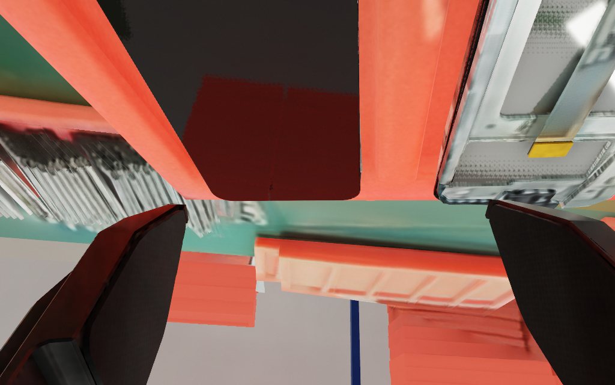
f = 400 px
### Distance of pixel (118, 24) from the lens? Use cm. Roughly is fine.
Pixel (118, 24) sits about 12cm away.

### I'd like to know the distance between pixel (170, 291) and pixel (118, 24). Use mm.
It's about 80mm.

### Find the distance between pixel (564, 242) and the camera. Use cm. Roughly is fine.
Roughly 8cm.

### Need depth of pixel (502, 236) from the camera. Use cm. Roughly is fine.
The camera is 10cm from pixel (502, 236).

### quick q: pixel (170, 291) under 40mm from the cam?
No

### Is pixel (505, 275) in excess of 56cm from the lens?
Yes

